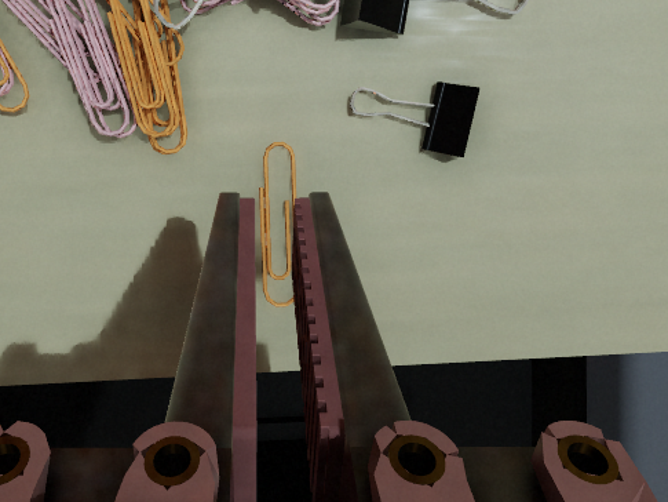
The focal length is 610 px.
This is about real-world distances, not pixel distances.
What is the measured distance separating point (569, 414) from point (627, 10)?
561 mm

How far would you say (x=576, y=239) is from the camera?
0.19 meters

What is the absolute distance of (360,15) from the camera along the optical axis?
153 mm

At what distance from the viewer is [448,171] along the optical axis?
17.9cm

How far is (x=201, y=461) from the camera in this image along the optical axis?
0.223 ft

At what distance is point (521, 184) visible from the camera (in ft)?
0.60

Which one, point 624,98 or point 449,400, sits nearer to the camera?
point 624,98

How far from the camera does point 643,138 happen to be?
18.4 cm

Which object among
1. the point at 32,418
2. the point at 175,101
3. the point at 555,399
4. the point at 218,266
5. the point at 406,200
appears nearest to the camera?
the point at 218,266

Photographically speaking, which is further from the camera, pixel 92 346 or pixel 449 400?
pixel 449 400

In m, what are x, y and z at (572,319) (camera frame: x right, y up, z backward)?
(0.068, -0.018, -0.193)

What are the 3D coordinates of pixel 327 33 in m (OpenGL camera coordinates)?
(-0.002, 0.060, -0.166)

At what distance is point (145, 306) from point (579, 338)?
126mm

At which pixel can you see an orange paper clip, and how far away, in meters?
[265, 240], 0.174 meters

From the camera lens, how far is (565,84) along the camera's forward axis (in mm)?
178

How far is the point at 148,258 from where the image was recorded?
6.78 inches

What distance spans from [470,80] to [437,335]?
0.07m

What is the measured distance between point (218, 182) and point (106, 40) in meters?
0.05
